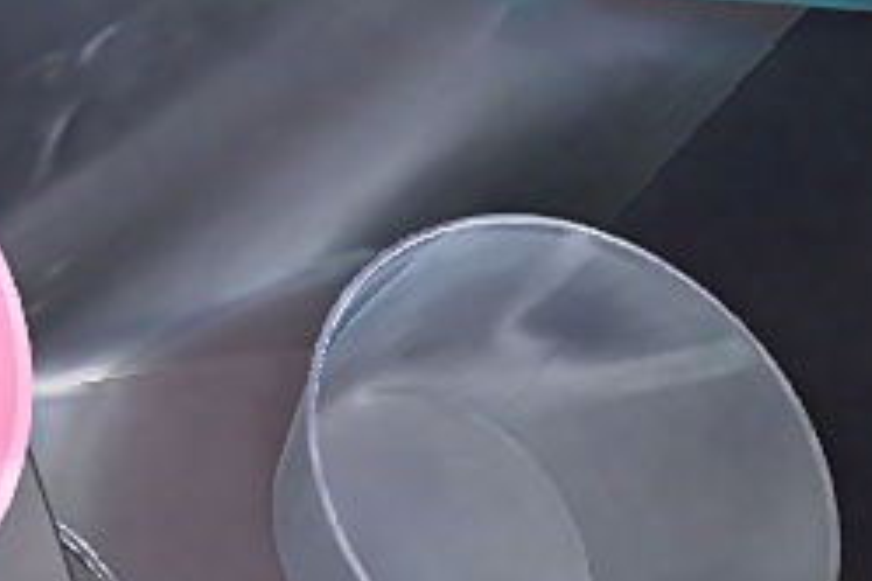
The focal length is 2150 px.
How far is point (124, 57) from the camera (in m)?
0.775
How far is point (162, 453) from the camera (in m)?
0.967
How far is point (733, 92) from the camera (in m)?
0.964
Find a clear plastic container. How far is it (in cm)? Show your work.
Position in the image: (485, 495)
Opposite edges: (291, 429), (840, 529)
Span in the image = √((840 - 291)² + (529 - 429)²) = 558 px
True span ≈ 23.9 cm
Distance = focal length × true span / span in the image = 2150 × 23.9 / 558 = 92.1 cm
